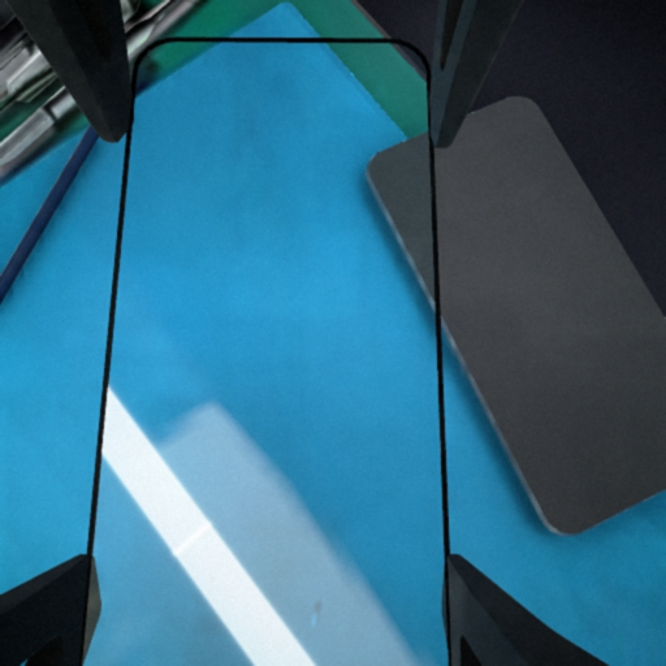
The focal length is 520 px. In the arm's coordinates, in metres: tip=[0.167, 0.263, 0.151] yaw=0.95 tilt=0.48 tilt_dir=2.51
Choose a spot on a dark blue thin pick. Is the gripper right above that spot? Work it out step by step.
Dark blue thin pick: at (18, 260)
Where the gripper would land: (294, 523)
Error right in the picture ≈ -0.101 m
Error up in the picture ≈ 0.091 m
Picture right, in the arm's axes = (cos(yaw), sin(yaw)) = (cos(0.95), sin(0.95)) = (0.582, 0.813)
Picture up, in the arm's axes = (-sin(yaw), cos(yaw)) = (-0.813, 0.582)
Move = error right × picture right + error up × picture up = -0.101 × (0.582, 0.813) + 0.091 × (-0.813, 0.582) = (-0.133, -0.029) m
New position = tip + move = (0.167, 0.263) + (-0.133, -0.029) = (0.034, 0.234) m
Distance to move = √((-0.133)² + (-0.029)²) = 0.136 m
Lined up (within 0.02 m)? 0.136 ≥ 0.02, so no
